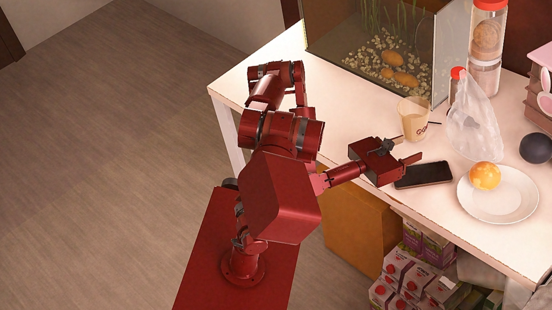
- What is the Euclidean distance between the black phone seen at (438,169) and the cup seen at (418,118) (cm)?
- About 14 centimeters apart.
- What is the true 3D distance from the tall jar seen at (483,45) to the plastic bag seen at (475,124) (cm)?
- Approximately 24 centimeters.
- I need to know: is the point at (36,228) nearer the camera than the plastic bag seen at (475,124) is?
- no
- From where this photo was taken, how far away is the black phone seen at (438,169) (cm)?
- That's 164 centimeters.
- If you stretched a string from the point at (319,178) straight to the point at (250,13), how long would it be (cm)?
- I get 191 centimeters.
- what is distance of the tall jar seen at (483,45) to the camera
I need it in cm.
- I'd say 167 centimeters.
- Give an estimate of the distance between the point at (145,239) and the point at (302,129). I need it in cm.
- 166 centimeters
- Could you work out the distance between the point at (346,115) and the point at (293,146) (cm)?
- 66 centimeters
